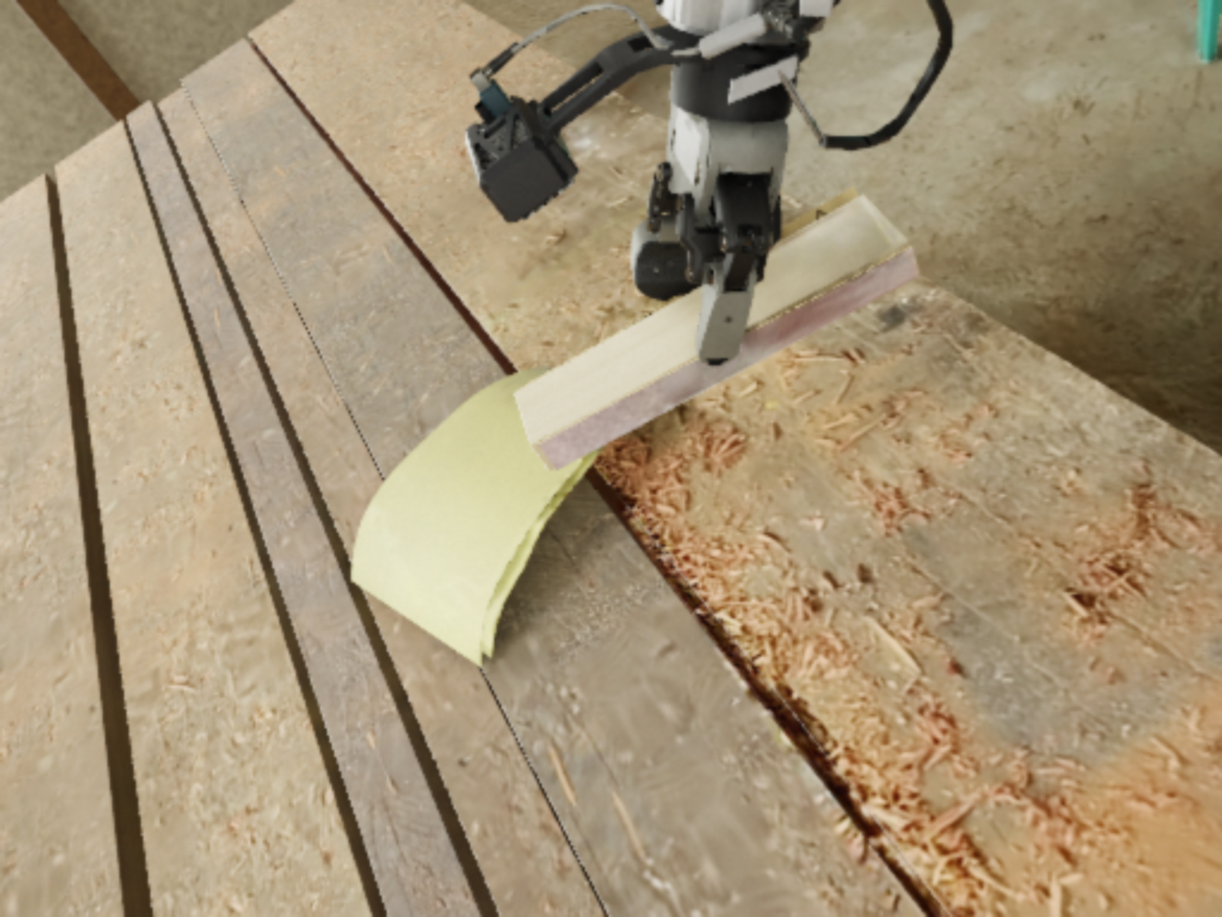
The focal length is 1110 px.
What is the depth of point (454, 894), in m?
0.55
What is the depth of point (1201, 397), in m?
1.43
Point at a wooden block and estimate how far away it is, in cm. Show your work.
Position in the image: (619, 395)
Edges: (525, 428), (894, 226)
Apparent size = √((894 - 525)² + (428 - 226)²) = 421 px
Real size ≈ 21.4 cm
Distance = focal length · real size / apparent size = 1110 · 21.4 / 421 = 56.4 cm
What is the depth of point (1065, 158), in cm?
183.4
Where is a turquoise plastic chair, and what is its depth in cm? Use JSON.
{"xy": [1208, 17], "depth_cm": 177.8}
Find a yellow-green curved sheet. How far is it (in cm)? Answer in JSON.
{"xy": [471, 548], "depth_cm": 66.4}
